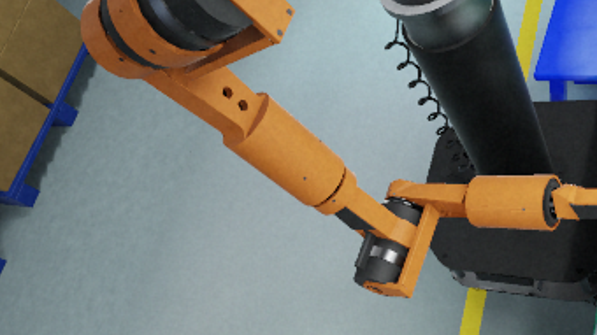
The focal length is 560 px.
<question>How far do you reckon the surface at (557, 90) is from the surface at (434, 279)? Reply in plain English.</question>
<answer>Looks like 0.68 m.</answer>
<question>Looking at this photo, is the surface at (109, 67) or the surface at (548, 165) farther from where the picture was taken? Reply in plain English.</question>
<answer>My answer is the surface at (548, 165).</answer>
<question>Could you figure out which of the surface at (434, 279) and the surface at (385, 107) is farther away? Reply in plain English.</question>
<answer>The surface at (385, 107) is further.</answer>
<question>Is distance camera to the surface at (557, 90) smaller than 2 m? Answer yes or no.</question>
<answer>Yes.</answer>
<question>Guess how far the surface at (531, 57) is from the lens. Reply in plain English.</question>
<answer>Around 1.96 m.</answer>
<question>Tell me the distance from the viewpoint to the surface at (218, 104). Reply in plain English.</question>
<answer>It's 0.54 m away.</answer>
